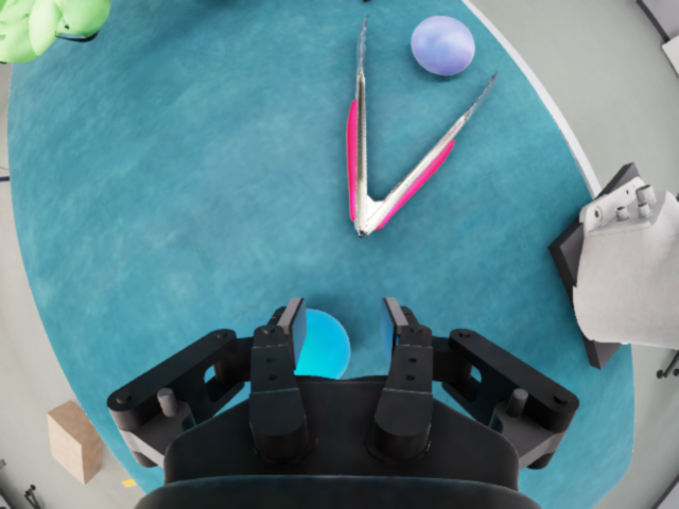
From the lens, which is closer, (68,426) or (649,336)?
(649,336)

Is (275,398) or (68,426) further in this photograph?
(68,426)

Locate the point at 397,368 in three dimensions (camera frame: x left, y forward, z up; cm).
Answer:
(-1.6, 7.6, -3.2)

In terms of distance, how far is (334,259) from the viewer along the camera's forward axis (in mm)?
245

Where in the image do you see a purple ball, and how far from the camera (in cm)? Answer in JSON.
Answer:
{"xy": [445, 49], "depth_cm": 19.7}

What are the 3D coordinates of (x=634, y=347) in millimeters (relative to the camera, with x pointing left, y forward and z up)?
(-1651, 985, -519)

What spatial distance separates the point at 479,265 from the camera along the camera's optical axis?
24.7 cm

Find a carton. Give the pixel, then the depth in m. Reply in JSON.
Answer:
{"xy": [85, 456], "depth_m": 0.787}

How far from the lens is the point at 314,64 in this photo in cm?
24.5

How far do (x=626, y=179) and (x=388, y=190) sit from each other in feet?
1.018

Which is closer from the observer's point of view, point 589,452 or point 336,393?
point 336,393

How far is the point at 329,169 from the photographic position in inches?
9.65

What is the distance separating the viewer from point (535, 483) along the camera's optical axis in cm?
24.8

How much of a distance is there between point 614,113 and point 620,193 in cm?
159.8

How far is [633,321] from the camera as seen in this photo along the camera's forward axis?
6.32 inches

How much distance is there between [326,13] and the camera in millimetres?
245

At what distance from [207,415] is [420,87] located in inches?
11.78

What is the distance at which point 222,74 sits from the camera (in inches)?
9.61

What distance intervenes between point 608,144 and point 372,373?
168.0 cm
